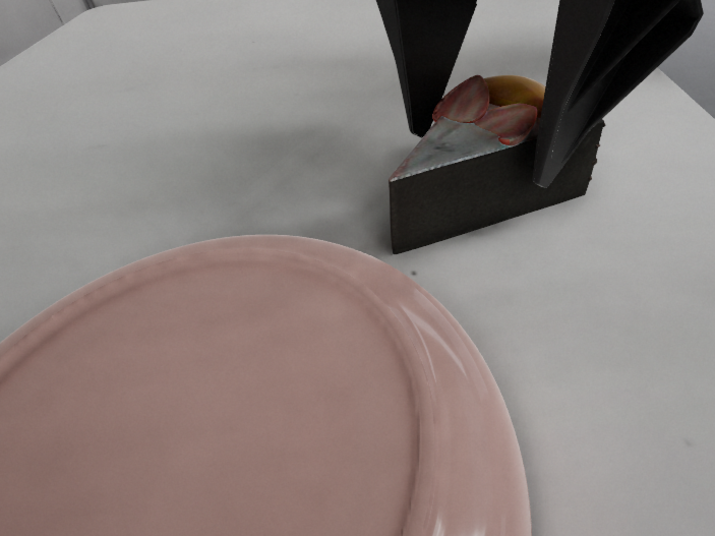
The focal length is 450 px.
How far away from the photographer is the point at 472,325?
17.6 cm

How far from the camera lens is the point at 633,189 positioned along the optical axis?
222 millimetres

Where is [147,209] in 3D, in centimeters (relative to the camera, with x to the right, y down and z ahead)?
(-11.9, -3.4, 25.8)

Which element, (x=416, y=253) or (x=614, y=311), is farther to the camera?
(x=416, y=253)

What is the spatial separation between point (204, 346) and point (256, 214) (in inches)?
4.26

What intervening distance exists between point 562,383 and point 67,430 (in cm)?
15.6

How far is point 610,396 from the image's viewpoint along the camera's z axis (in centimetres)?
15.0

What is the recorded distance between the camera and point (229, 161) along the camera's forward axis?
0.286 metres

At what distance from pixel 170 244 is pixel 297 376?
13.1cm

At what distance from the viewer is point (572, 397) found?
0.495 feet

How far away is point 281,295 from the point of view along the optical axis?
0.162 metres

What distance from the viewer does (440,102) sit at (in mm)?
214

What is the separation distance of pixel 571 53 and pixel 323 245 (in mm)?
110

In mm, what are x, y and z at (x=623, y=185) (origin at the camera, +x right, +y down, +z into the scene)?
(135, -42, 225)

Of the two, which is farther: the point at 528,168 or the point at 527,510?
the point at 528,168

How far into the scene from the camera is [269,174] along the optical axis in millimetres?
270

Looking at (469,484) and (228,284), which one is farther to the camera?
(228,284)

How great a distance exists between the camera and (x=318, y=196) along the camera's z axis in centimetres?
24.8

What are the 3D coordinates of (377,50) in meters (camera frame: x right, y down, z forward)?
(0.018, -0.191, 0.393)

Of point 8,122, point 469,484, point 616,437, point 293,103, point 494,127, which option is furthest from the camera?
point 8,122

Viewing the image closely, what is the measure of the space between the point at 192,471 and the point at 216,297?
62 millimetres

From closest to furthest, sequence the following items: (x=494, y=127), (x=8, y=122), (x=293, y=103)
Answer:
(x=494, y=127), (x=293, y=103), (x=8, y=122)

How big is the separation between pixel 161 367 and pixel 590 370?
0.144 metres
